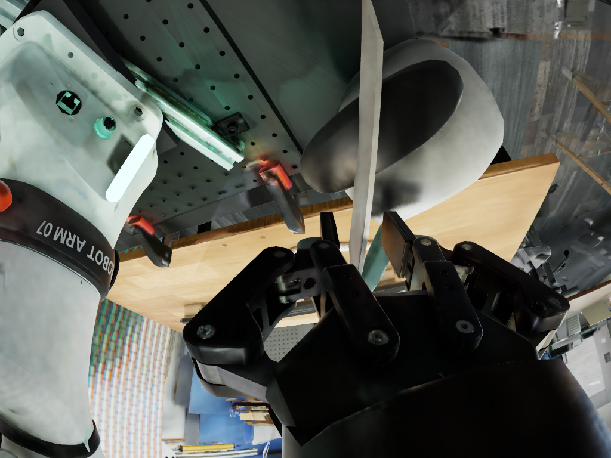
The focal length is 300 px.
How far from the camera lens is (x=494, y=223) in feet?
1.780

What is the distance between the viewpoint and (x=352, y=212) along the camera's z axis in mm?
168

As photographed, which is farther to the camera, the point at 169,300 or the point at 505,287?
the point at 169,300

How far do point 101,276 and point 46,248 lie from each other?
1.91 inches

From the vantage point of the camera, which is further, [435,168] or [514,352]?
[435,168]

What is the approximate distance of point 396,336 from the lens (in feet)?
0.234

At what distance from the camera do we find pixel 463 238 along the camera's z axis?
0.585 metres

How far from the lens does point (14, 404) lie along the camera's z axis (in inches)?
3.70

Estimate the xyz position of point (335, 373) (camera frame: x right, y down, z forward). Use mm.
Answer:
(8, 36, 69)

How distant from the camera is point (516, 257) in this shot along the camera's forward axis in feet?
4.317

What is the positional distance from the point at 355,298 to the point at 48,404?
185 millimetres

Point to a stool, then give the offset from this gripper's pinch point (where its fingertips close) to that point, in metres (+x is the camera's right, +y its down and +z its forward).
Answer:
(602,182), offset (1.294, -0.207, 0.694)

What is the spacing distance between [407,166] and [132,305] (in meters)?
0.966

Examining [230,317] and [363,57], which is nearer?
[230,317]

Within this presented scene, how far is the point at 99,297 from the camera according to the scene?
19.0 centimetres

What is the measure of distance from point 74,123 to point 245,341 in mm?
203

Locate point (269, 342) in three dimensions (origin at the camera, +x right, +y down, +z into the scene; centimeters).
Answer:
(-19.6, 62.3, 157.6)

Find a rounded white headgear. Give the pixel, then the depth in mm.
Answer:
(385, 150), 141 mm

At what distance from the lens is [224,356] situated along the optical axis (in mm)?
76
